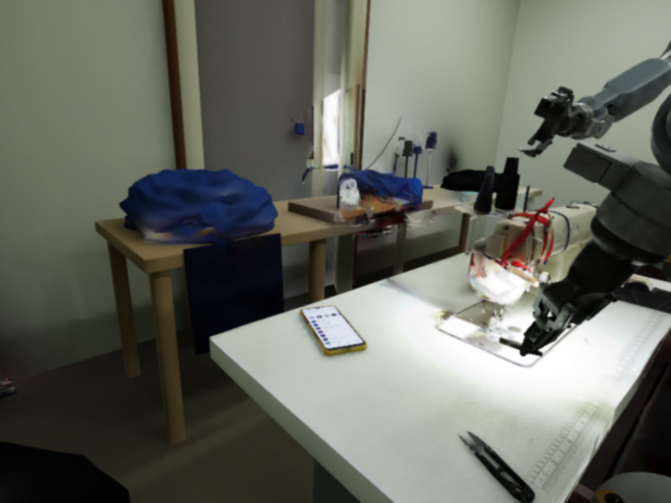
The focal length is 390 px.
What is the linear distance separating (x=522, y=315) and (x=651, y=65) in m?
0.705

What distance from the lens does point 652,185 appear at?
1.065ft

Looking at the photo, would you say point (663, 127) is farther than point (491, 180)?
No

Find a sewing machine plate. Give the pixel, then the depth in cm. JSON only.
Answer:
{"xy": [486, 342], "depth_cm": 69.8}

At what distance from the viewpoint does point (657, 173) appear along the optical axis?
35.4 centimetres

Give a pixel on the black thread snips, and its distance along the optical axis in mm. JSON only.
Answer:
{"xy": [526, 494], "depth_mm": 396}

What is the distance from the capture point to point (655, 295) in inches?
35.72

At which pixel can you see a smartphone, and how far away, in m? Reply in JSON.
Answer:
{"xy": [338, 333], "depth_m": 0.693}

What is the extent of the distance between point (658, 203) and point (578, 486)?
130.5cm

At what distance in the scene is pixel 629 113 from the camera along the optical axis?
97.3 centimetres

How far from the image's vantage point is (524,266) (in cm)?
63.4

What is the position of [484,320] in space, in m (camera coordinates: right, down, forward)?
(0.302, 0.139, 0.786)

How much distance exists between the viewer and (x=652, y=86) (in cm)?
92.7

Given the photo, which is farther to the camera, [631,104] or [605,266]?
[631,104]

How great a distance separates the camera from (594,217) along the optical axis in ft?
1.257

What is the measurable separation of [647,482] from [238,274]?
1.292 m

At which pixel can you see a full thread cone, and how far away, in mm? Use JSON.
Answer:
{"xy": [509, 173], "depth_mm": 1098}

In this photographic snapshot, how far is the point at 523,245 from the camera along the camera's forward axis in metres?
0.640

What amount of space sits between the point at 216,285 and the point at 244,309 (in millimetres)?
146

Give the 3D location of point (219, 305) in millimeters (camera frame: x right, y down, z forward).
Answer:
(-391, 182, 1311)

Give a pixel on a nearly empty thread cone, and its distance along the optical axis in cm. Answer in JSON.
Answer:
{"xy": [482, 207], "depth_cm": 106.0}
